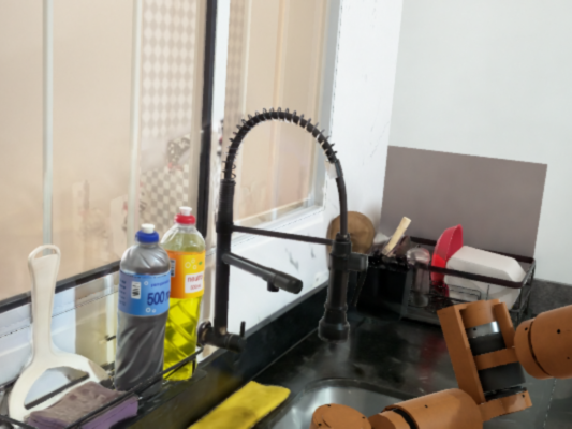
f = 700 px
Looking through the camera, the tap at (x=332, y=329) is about 112.0 cm away.
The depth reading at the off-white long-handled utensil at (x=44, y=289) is 86.0 cm.
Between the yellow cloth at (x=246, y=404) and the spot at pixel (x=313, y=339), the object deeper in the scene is the spot at pixel (x=313, y=339).
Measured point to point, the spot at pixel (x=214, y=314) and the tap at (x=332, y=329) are 22.5 cm apart.
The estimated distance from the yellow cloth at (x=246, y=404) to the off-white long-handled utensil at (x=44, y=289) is 54.4 cm.
